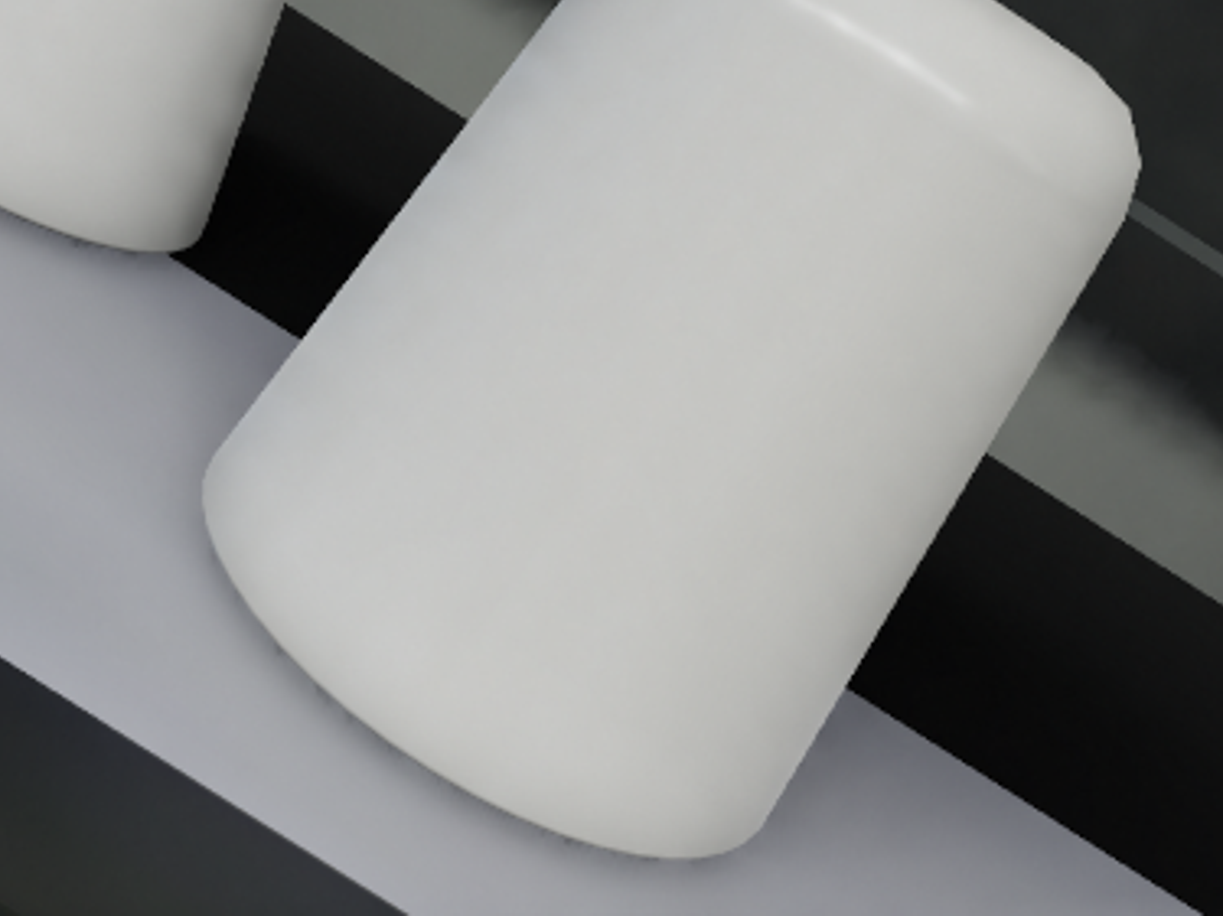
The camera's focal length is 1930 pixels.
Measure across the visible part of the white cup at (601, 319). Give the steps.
Real span ≈ 6.6 cm
Opposite edges: (407, 202), (941, 523)
Span in the image = √((941 - 407)² + (523 - 202)²) = 623 px
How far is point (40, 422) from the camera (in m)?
0.218
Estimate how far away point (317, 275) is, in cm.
31.0
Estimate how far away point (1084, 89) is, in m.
0.188
